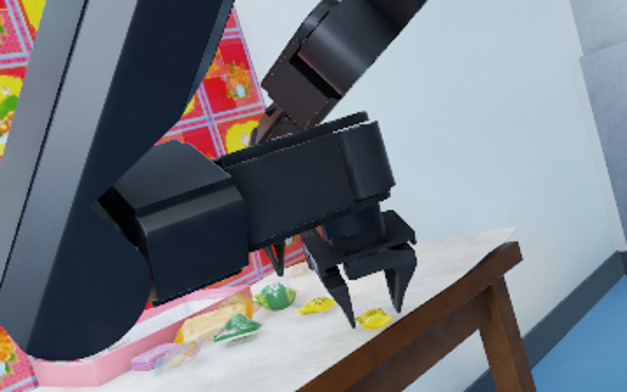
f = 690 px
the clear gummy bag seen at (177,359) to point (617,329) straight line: 1.667 m
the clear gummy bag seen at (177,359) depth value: 0.797 m
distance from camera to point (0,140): 0.983 m
